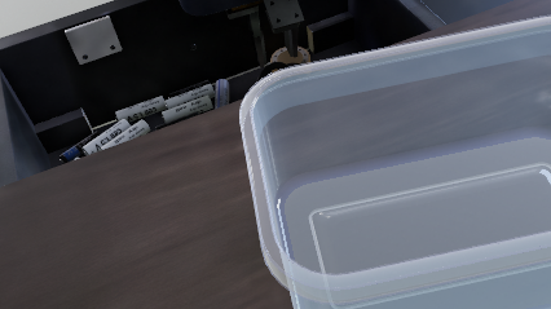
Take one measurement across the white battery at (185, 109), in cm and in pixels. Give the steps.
Physical size ≈ 4.9 cm
Opposite edges: (163, 117), (210, 101)
Size in the image = √((210 - 163)² + (117 - 101)²) = 50 px
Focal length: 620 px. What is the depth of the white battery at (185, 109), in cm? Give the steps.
Distance from the camera = focal length × physical size / size in the image = 620 × 4.9 / 50 = 60.8 cm
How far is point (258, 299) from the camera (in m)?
0.291
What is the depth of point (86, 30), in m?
0.544
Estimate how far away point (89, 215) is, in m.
0.337
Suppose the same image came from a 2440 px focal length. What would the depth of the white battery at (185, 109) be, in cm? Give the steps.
Distance from the camera = focal length × physical size / size in the image = 2440 × 4.9 / 50 = 239.1 cm
